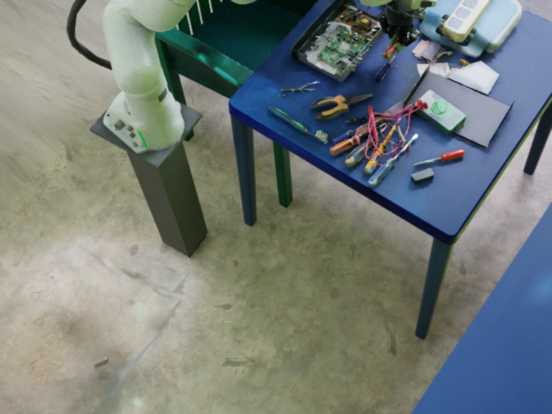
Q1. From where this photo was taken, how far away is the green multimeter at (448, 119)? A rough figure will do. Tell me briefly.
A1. The green multimeter at (448, 119) sits about 2.1 m away.

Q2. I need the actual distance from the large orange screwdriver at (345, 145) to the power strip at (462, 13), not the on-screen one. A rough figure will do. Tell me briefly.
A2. approx 0.5 m

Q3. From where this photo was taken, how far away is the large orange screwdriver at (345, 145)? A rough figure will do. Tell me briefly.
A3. That's 2.0 m.

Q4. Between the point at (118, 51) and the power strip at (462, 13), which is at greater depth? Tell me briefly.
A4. The power strip at (462, 13) is deeper.

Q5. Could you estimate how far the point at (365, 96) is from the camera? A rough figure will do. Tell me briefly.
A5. Its depth is about 2.1 m.

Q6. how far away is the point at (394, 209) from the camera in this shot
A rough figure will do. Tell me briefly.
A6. About 2.0 m from the camera.

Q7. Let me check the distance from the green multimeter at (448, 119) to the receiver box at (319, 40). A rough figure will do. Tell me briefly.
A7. Estimated: 0.5 m.

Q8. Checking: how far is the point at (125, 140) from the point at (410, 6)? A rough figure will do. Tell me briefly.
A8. That's roughly 0.8 m.

